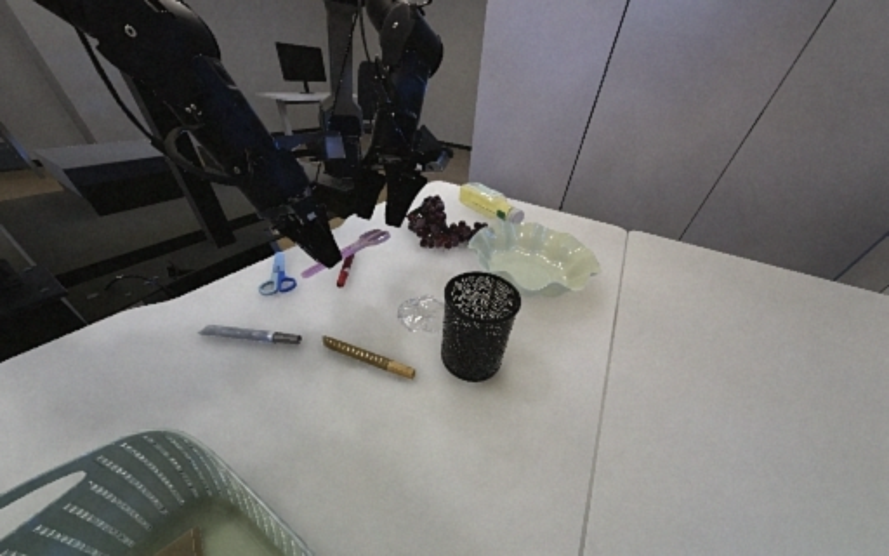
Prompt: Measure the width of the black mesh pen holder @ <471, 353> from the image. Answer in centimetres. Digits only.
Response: 7.4

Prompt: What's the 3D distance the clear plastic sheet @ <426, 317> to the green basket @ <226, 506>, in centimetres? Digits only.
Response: 25.3

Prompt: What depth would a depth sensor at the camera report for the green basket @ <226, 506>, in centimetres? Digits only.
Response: 21.7

